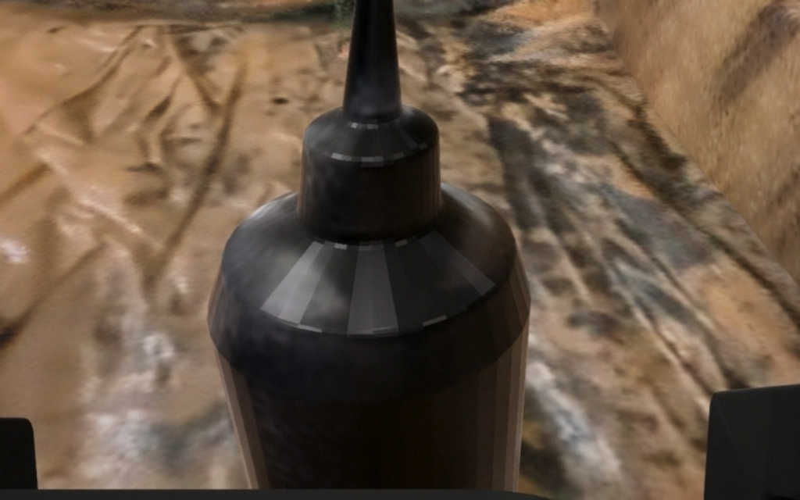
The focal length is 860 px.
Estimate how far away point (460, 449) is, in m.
0.134
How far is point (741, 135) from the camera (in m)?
0.339
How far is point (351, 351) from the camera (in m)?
0.119
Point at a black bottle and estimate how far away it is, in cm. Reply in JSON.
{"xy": [380, 345], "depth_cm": 11.9}
